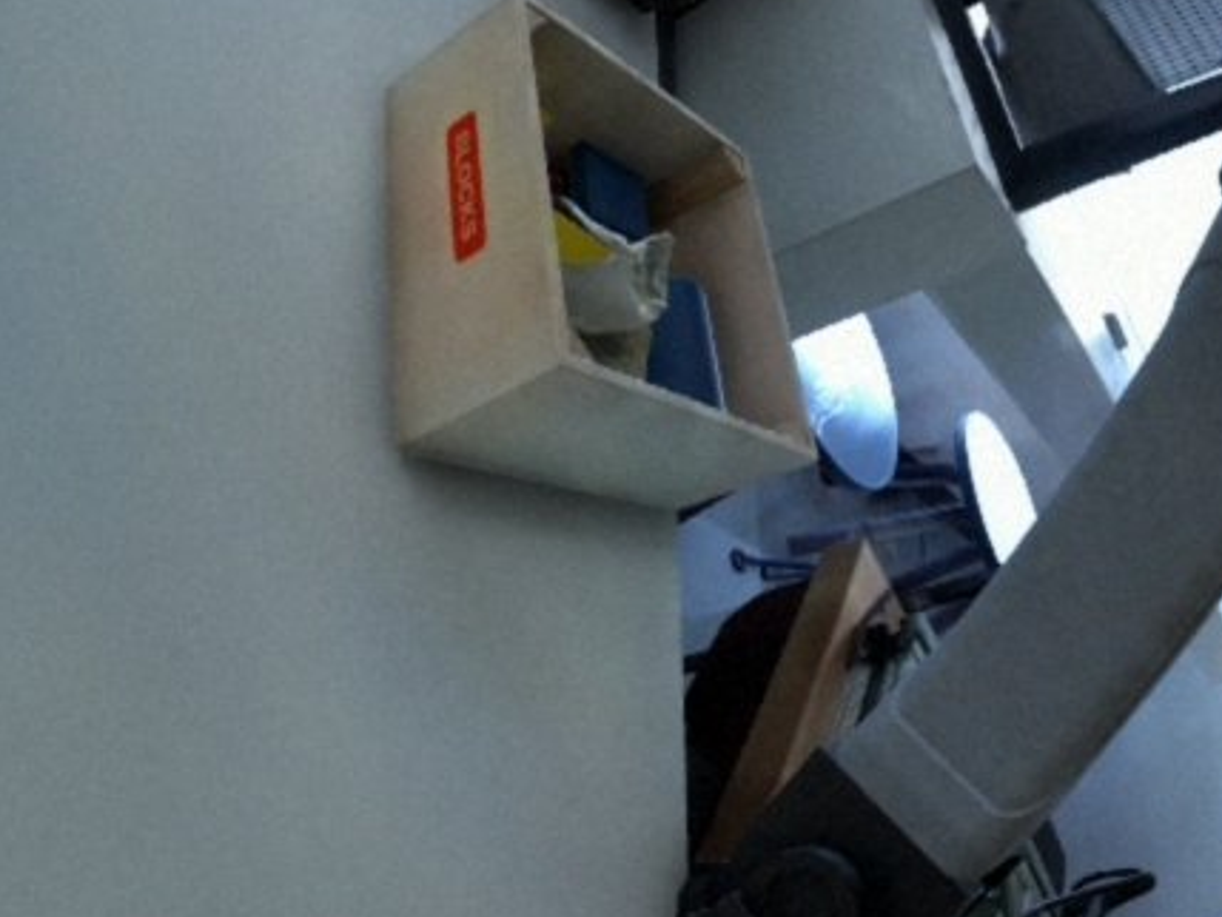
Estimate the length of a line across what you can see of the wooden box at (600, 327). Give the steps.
Physical size ≈ 15.2 cm
Edges: (588, 37), (607, 495)
Size in pixels = sqrt((607 - 588)^2 + (495 - 37)^2) = 458 px
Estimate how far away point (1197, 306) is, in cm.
21.4
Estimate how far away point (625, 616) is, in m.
0.313
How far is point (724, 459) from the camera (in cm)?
30.4
